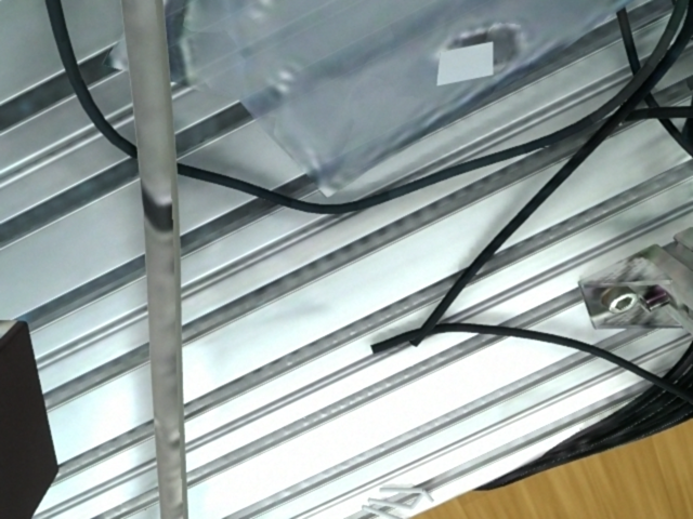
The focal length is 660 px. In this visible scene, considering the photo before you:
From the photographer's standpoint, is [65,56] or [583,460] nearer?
[65,56]

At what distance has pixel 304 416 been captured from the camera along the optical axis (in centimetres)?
34.6

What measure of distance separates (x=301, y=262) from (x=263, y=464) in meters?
0.12

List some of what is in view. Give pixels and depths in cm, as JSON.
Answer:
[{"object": "black cable", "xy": [519, 151], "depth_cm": 27.9}]

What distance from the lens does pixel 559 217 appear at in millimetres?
316

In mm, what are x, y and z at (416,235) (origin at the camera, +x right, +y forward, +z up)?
(33, 308, 11)

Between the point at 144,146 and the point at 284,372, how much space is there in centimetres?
14.4

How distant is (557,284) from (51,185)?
0.24 meters

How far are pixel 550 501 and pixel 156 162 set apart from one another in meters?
1.52

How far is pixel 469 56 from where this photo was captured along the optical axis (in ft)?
0.82

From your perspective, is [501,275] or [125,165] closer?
[125,165]

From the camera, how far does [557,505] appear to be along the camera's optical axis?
5.047ft

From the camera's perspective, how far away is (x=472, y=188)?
0.32 meters

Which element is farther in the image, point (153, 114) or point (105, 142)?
point (105, 142)

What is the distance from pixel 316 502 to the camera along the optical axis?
0.38m

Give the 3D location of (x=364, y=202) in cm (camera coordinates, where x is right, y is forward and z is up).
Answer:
(0.8, 28.9, 2.5)

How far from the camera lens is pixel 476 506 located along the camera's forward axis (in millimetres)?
1496

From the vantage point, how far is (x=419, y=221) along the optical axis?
1.039ft
